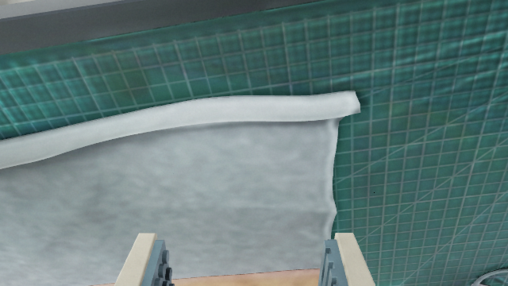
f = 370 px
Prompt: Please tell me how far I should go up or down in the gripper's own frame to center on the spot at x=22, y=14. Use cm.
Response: Up by 3.8 cm.

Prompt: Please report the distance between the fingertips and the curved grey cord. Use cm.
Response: 27.6 cm.

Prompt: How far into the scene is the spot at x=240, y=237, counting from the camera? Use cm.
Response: 26.0 cm.

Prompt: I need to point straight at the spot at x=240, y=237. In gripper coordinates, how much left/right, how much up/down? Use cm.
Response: Left by 0.8 cm / down by 11.5 cm.

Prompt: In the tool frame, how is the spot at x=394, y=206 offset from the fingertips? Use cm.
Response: Right by 9.4 cm / down by 8.6 cm / forward by 12.2 cm.

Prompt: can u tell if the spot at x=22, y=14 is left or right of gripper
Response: Left.

